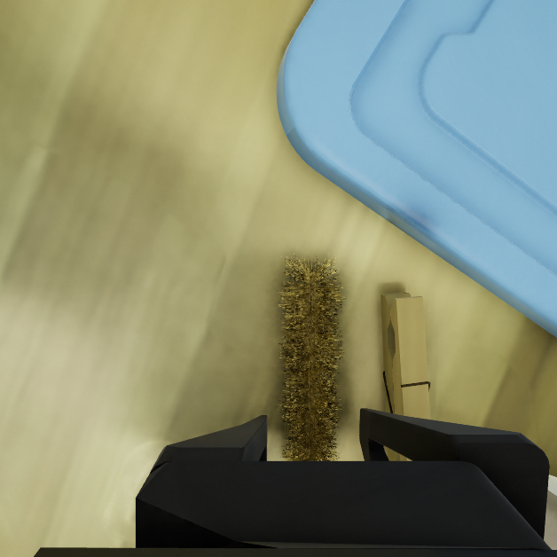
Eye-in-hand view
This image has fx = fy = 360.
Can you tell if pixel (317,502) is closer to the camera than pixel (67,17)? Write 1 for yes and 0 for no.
1

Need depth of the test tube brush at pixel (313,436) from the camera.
The depth is 15.2 centimetres.

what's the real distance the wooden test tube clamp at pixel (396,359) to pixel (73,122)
approx 15.9 centimetres

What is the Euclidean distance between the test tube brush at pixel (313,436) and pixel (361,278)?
It's about 7.1 centimetres.

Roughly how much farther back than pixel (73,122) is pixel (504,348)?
Around 3.7 centimetres deeper.

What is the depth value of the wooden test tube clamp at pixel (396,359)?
Roughly 15.1 centimetres from the viewpoint.

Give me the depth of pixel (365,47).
Roughly 13.7 centimetres from the viewpoint.

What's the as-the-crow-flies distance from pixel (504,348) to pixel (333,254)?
It's about 9.6 centimetres.

